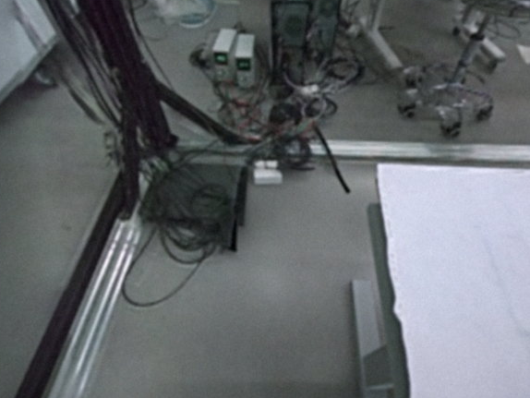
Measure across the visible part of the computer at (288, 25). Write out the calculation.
True size ≈ 17.3 cm
Edge pixels: (268, 25), (307, 25)
Size in pixels = 307 - 268 = 39 px
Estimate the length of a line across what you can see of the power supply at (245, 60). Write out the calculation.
True size ≈ 26.8 cm
Edge pixels: (245, 34), (245, 87)
Size in pixels = 87 - 34 = 53 px
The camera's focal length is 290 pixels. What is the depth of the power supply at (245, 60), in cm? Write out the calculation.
Depth = focal length · true size / size in pixels = 290 · 26.8 / 53 = 146.6 cm
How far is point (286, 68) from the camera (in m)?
1.462
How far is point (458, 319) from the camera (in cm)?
34.4
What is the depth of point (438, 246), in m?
0.395
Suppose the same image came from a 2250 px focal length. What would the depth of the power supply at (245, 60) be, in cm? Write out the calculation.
Depth = focal length · true size / size in pixels = 2250 · 26.8 / 53 = 1137.7 cm
